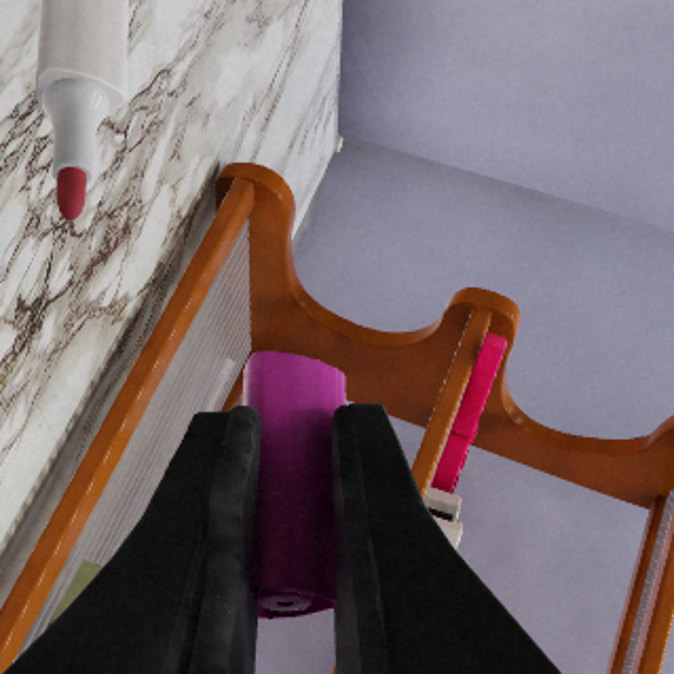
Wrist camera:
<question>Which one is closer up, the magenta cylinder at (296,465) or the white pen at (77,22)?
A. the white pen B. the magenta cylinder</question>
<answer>B</answer>
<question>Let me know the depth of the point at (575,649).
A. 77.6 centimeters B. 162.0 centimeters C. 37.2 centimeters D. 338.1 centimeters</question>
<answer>A</answer>
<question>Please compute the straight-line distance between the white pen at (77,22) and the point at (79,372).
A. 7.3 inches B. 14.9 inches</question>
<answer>B</answer>
